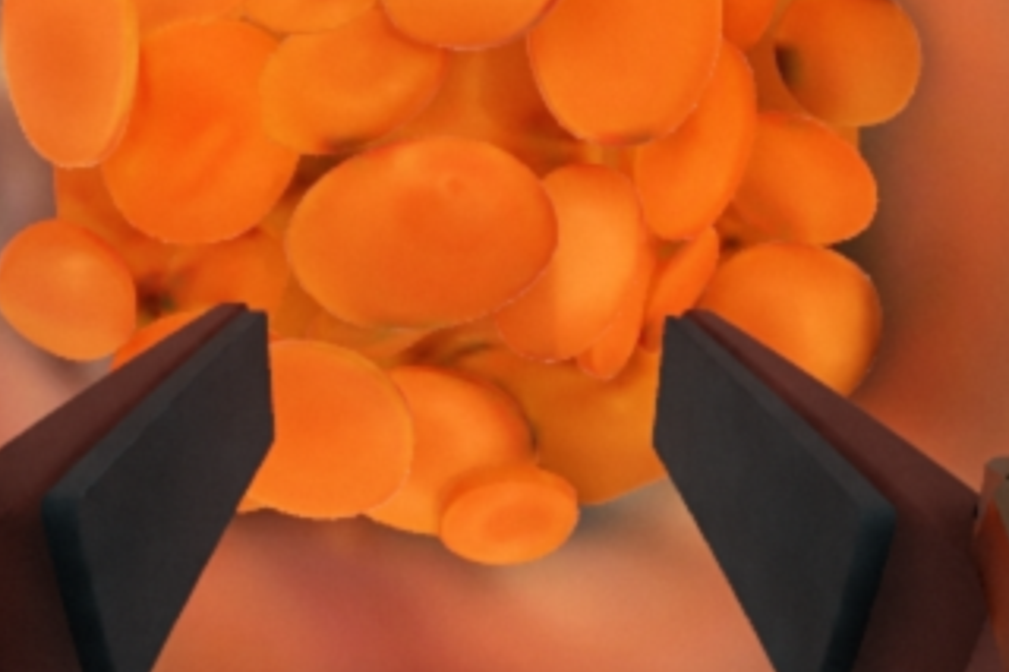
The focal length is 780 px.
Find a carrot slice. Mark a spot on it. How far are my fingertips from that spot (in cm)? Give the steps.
Where the fingertips would meet: pixel (464, 369), depth ≈ 11.0 cm
Carrot slice: pixel (433, 247), depth ≈ 12.5 cm
Ahead = object depth − fingertip depth = 12.5 − 11.0 = 1.5 cm
Right of the fingertips ≈ -0.5 cm
Down from the fingertips ≈ -2.2 cm
Straight-line distance = √(ahead² + right² + down²) = √(1.5² + (-0.5)² + (-2.2)²) = 2.7 cm
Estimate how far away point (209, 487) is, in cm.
8.0
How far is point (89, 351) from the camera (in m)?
0.160
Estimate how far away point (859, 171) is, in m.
0.136
